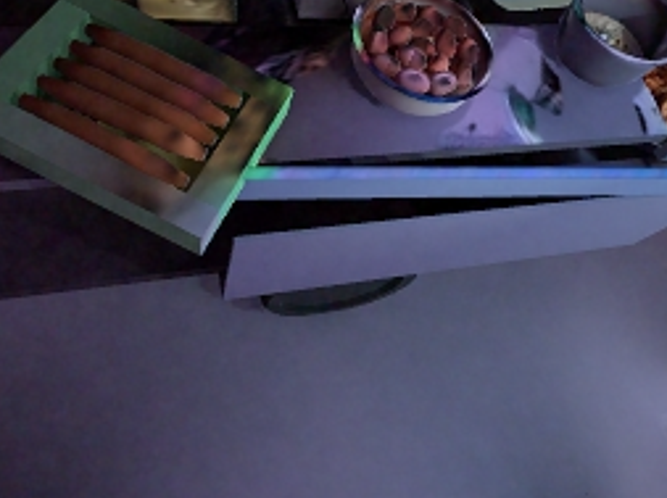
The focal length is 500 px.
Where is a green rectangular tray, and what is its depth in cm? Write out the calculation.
Position in the image: (154, 83)
Endpoints: (7, 50), (244, 172)
Apparent size = √((244 - 7)² + (172 - 50)²) = 267 px
Physical size ≈ 38.3 cm
Distance from the camera = focal length · physical size / apparent size = 500 · 38.3 / 267 = 71.7 cm
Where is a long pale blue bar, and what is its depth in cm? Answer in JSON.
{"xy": [502, 183], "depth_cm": 87.7}
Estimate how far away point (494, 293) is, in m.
2.072
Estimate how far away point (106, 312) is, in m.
1.752
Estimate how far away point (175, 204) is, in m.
0.681
